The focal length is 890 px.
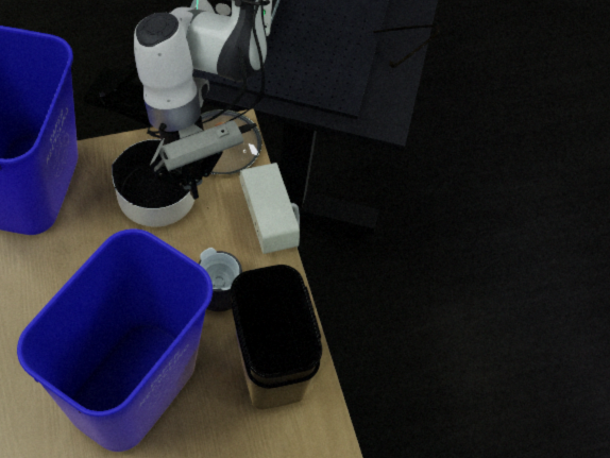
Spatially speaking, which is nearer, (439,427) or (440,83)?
(439,427)

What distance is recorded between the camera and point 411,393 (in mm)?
2423

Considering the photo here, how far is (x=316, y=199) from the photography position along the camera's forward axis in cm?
260.9

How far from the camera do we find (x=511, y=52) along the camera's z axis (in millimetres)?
3067

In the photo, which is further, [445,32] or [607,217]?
[445,32]

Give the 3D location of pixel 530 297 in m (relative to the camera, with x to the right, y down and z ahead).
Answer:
(0.655, 0.197, 2.601)

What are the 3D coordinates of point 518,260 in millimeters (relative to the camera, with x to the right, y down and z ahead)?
(632, 94, 2657)

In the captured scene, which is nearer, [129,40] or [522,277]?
[522,277]

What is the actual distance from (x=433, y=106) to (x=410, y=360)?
2.941 feet

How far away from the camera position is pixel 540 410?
243.2cm

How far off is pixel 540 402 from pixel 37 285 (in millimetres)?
1420

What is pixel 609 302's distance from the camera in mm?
2614

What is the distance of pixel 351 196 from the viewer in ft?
8.924

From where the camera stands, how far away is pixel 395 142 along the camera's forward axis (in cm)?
193.9

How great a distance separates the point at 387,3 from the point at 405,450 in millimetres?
1142

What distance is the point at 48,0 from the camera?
9.873 ft

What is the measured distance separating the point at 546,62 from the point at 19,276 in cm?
204.8
